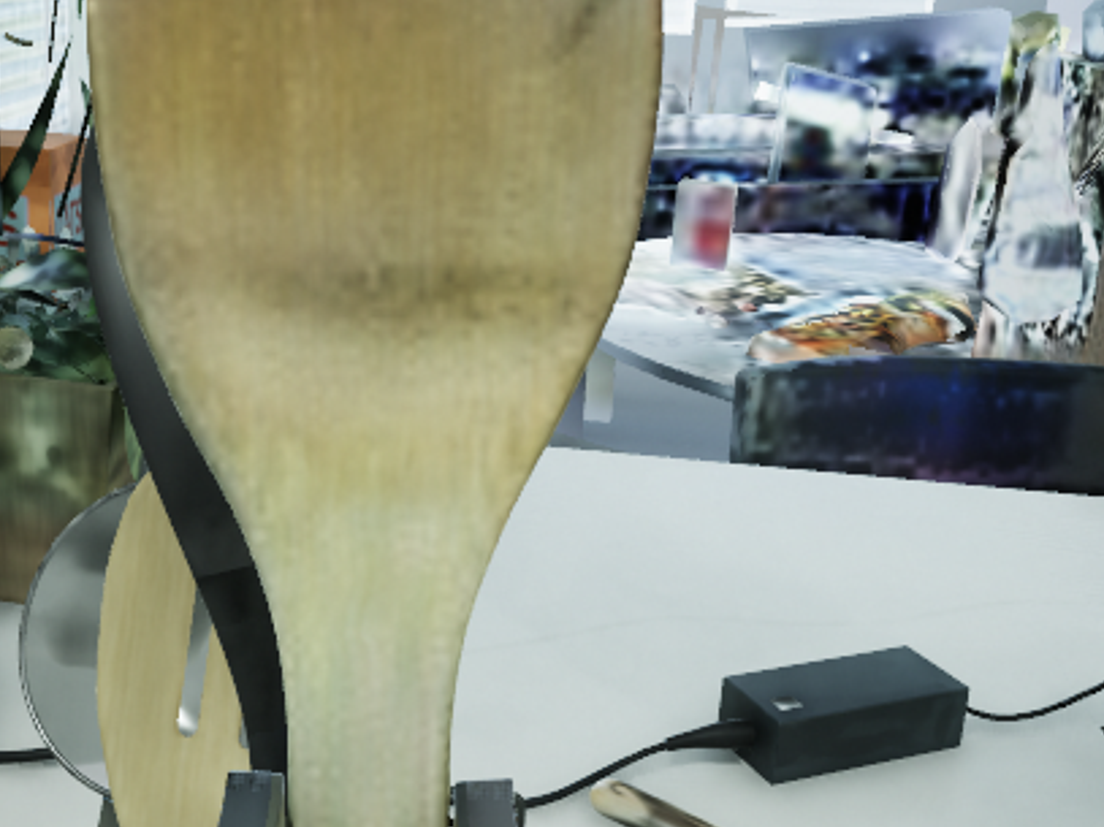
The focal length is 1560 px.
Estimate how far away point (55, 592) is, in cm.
33.5
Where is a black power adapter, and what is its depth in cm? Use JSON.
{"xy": [839, 711], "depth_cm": 70.4}
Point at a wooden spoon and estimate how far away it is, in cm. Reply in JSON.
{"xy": [324, 305], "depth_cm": 17.6}
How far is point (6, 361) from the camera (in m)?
0.78
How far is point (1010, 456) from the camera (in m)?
1.27
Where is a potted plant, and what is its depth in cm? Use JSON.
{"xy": [42, 405], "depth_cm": 78.2}
